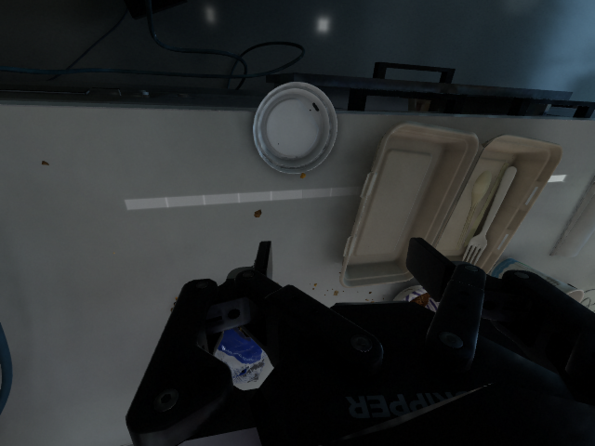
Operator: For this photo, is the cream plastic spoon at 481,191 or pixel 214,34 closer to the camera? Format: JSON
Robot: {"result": "cream plastic spoon at 481,191"}
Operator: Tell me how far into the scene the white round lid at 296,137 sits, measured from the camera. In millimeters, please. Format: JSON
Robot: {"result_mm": 287}
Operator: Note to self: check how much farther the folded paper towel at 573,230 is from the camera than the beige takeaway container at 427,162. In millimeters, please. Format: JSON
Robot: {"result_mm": 203}
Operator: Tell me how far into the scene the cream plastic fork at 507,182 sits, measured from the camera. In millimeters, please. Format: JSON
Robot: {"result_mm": 395}
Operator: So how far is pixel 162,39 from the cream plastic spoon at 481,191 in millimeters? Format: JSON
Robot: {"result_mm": 1059}
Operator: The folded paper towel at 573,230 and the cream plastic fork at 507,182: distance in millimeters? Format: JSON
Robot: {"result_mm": 308}
